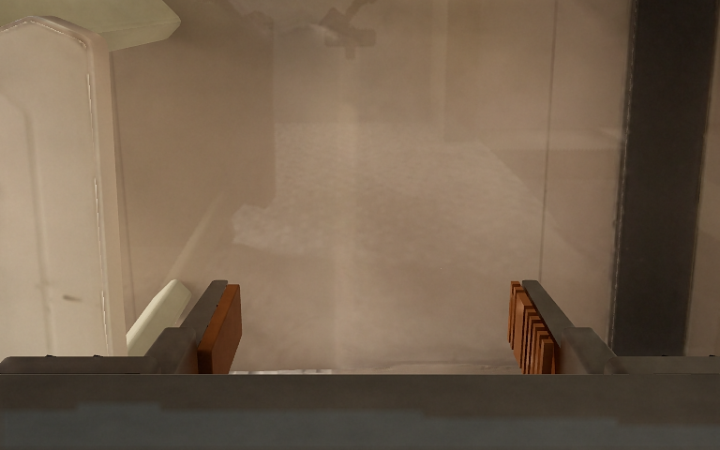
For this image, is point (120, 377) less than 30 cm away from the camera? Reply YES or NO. YES
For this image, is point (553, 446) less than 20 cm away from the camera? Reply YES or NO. YES
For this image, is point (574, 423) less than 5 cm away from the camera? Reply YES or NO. NO
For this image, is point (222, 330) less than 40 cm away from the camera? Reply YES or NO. YES
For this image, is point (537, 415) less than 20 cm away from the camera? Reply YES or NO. YES
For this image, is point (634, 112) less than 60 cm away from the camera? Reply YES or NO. NO
